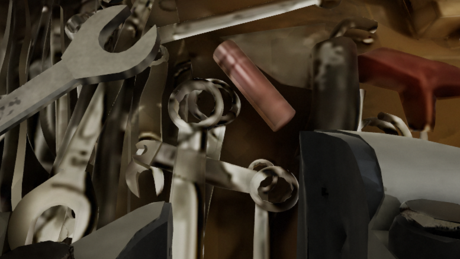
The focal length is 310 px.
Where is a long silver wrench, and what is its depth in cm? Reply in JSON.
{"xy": [191, 218], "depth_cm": 14.5}
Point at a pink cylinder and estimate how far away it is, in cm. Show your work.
Position in the image: (247, 80)
Edges: (218, 45), (287, 124)
Size in the image = √((287 − 218)² + (124 − 45)²) = 105 px
True size ≈ 6.8 cm
Depth = focal length × true size / size in the image = 310 × 6.8 / 105 = 20.1 cm
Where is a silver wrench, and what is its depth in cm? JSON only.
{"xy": [184, 31], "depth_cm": 21.9}
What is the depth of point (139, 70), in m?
0.17
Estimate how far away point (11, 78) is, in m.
0.18
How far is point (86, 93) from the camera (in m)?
0.18
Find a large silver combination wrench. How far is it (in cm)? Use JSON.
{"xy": [90, 69], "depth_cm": 16.8}
